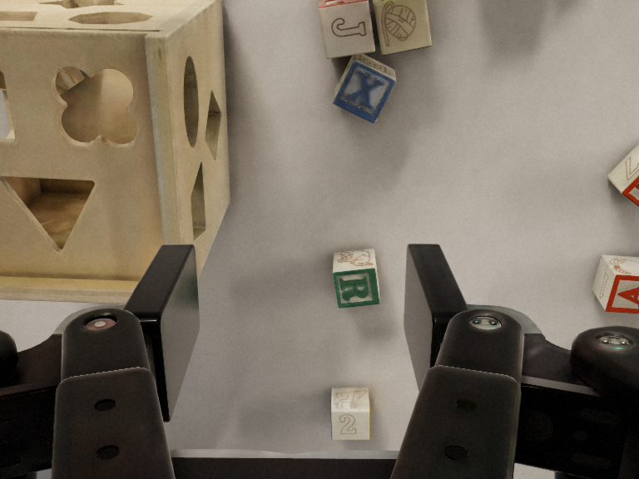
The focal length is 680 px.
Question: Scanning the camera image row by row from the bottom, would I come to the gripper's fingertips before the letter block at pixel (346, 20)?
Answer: Yep

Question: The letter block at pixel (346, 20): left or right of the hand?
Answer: Right

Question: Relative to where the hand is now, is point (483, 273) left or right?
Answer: Right

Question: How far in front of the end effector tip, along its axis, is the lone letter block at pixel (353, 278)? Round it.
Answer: Approx. 12 inches

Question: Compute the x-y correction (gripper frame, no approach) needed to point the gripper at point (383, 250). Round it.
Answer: Right: 2 inches, down: 5 inches

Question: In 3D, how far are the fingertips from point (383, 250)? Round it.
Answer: Approx. 14 inches

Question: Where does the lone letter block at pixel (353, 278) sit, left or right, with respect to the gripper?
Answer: Right

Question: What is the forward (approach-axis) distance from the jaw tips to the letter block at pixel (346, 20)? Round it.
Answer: Approx. 11 inches

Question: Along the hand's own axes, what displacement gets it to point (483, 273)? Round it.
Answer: Right: 5 inches, down: 5 inches, forward: 13 inches

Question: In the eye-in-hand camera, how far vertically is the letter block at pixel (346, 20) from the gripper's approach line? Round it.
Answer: Up: 2 inches

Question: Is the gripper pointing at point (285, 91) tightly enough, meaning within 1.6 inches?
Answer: Yep

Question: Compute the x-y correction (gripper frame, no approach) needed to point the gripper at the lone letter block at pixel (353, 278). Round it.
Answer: Right: 1 inch; down: 5 inches

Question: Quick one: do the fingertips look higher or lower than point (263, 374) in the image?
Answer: Higher

